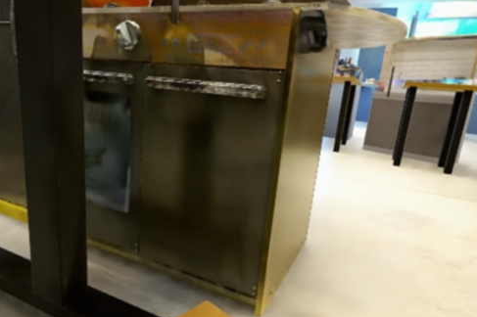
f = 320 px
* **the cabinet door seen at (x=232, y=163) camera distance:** 24 in
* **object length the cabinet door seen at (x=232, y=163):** 17 in
